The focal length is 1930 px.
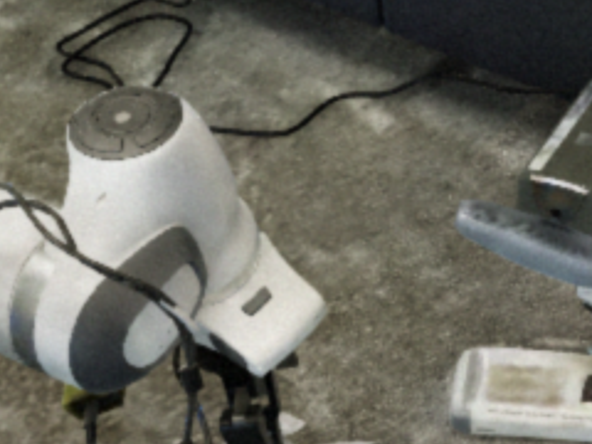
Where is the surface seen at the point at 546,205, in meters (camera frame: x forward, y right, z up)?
(1.642, 0.214, 0.014)

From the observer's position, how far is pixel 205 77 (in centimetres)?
194.0

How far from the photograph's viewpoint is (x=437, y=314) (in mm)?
1659

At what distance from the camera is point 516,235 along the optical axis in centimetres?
142.7

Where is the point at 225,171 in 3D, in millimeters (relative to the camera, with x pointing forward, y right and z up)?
(1198, -43, 31)

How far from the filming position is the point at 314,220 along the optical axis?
1766mm

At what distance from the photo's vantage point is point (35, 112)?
6.334 ft

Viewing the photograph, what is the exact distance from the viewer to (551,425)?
1.532 m

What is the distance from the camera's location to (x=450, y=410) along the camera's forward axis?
1.562 meters

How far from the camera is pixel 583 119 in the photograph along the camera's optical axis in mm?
1675

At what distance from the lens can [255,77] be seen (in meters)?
1.931
